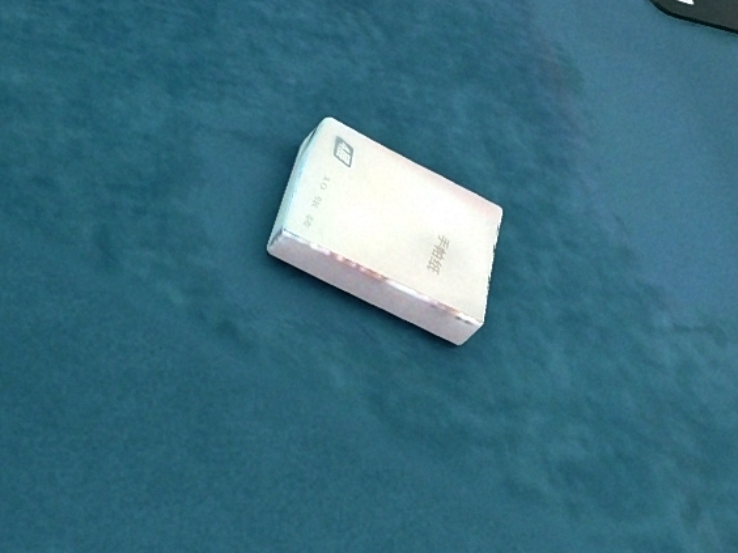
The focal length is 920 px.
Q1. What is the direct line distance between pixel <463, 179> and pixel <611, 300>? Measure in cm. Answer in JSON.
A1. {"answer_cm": 7.7}

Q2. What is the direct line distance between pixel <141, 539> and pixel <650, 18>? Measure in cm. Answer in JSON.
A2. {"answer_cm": 38.6}

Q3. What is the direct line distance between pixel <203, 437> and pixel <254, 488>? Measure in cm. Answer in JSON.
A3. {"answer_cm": 2.1}

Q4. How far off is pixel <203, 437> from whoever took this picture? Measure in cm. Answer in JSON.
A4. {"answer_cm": 27.3}

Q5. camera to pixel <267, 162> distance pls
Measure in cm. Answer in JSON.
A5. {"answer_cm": 33.7}

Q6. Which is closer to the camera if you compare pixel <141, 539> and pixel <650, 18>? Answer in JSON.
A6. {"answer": "pixel <141, 539>"}

